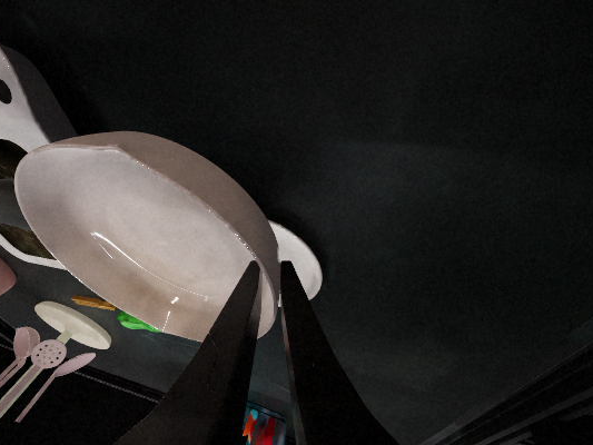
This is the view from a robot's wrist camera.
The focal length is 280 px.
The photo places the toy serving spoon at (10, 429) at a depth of 343 mm.
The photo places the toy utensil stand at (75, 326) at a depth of 433 mm.
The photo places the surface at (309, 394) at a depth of 69 mm.
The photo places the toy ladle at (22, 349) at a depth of 393 mm.
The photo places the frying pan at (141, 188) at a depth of 110 mm.
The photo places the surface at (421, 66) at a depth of 112 mm.
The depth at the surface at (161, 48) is 132 mm.
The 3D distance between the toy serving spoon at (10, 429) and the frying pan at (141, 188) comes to 471 mm.
